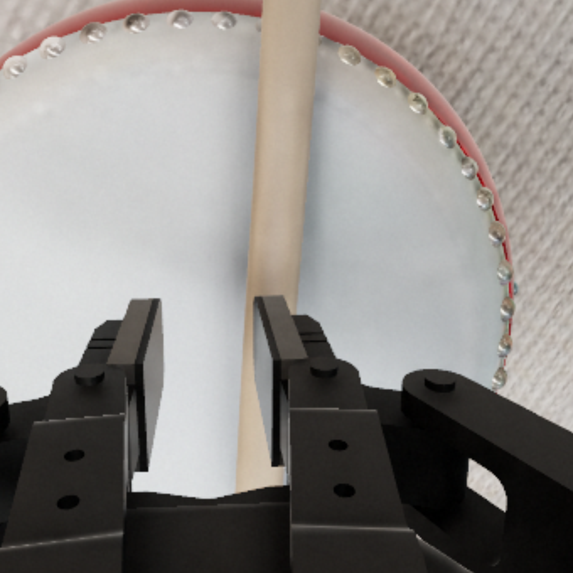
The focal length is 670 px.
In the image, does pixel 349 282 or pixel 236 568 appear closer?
pixel 236 568

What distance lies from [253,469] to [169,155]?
10.0cm

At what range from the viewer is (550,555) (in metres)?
0.092

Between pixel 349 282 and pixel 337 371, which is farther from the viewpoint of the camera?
pixel 349 282

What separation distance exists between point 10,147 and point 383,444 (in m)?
0.150

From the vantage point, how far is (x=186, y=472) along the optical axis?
23.1 centimetres

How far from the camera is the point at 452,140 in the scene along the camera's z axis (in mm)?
209

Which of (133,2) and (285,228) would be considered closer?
(285,228)

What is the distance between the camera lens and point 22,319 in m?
0.207

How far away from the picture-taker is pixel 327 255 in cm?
20.8

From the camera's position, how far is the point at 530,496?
0.305 feet

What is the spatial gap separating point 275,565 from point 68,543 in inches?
0.89

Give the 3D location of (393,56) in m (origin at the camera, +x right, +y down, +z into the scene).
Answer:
(0.036, -0.077, 0.220)

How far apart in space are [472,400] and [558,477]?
20 mm

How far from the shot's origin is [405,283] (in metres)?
0.213

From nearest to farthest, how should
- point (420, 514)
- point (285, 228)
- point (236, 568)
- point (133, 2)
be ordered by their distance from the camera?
point (236, 568), point (420, 514), point (285, 228), point (133, 2)

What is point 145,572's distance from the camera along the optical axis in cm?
7.3

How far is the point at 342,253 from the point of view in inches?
8.18

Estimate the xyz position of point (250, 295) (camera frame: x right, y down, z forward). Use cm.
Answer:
(-1.1, 0.3, 19.5)

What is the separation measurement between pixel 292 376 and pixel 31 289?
4.77 inches

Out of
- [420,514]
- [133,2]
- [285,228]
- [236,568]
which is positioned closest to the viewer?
[236,568]

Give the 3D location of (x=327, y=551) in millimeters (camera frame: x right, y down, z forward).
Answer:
(4, 25, 65)

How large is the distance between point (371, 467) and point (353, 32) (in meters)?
0.170
